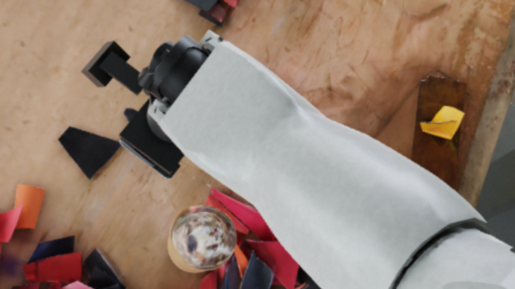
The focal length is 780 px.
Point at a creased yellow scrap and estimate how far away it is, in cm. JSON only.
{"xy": [449, 118], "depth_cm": 98.4}
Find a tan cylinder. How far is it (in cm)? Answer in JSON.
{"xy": [212, 232], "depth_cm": 78.7}
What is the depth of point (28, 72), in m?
0.925
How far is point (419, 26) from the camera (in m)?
1.024
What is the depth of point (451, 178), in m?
0.972
